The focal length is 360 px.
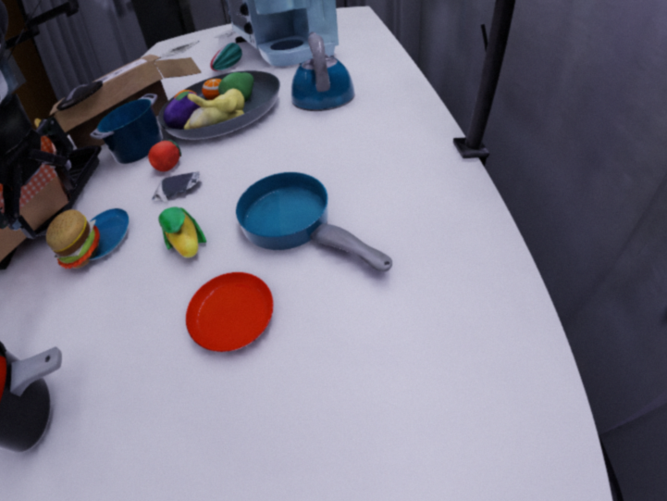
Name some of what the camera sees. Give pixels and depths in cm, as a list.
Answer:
- red plate [250,301]: 36.6 cm
- blue frying pan [290,214]: 44.3 cm
- toy hamburger [67,235]: 37.4 cm
- small blue plate [115,220]: 47.1 cm
- blue pot [132,130]: 52.9 cm
- black pot [26,400]: 24.5 cm

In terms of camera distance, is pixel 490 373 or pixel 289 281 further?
pixel 289 281

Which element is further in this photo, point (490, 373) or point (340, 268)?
point (340, 268)

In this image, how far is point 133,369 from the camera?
0.321 m

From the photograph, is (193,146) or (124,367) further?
(193,146)

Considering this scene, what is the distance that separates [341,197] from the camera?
1.505ft

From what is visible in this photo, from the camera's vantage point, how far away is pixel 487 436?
258mm

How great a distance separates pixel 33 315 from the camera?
0.373 metres

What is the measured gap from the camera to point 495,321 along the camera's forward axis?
0.328 metres

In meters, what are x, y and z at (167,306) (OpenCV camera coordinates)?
(-0.187, 0.064, 0.370)

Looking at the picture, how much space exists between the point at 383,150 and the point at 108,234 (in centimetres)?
43.1

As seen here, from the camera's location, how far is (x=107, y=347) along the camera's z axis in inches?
13.35

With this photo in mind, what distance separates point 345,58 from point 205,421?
2.682ft

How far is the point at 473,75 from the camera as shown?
1270 mm

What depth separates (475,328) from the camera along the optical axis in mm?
326

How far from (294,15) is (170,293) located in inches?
30.60

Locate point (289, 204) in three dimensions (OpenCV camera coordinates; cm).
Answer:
(-5.7, -6.0, 45.4)

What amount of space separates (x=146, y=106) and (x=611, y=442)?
1466 millimetres
